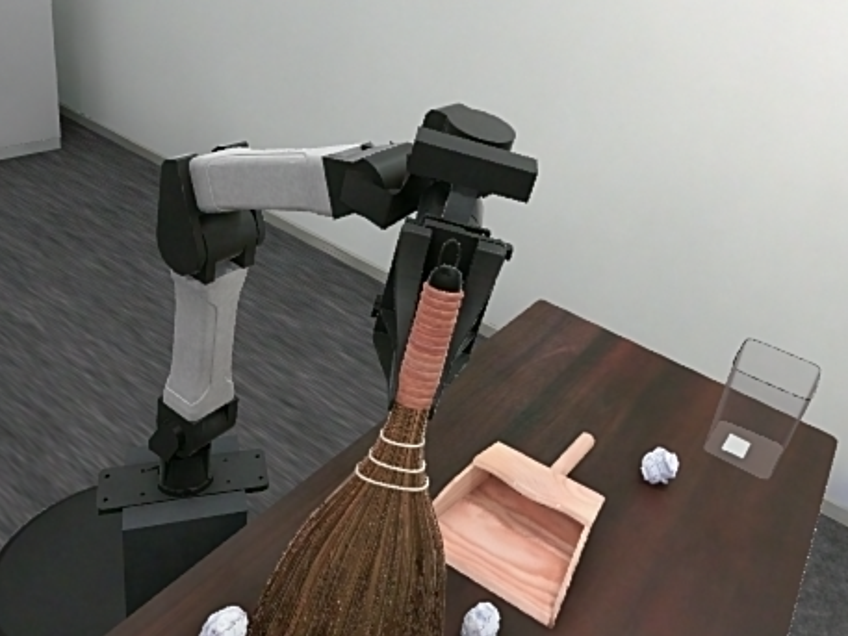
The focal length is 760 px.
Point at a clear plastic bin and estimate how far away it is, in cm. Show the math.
Position in the image: (765, 414)
Opposite edges: (730, 465), (786, 352)
Size in pixels = √((786 − 730)² + (465 − 352)²) = 126 px
Physical size ≈ 19.8 cm
Depth = focal length × physical size / size in pixels = 760 × 19.8 / 126 = 119.4 cm
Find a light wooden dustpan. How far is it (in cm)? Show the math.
Position in the image: (518, 557)
Opposite edges: (451, 483), (586, 537)
Size in pixels = √((586 − 451)² + (537 − 483)²) = 145 px
Physical size ≈ 18.4 cm
Depth = focal length × physical size / size in pixels = 760 × 18.4 / 145 = 96.4 cm
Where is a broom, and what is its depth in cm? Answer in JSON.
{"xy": [362, 603], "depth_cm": 53.9}
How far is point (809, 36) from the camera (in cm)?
187.2
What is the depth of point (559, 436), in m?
1.18
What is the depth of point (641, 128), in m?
2.18
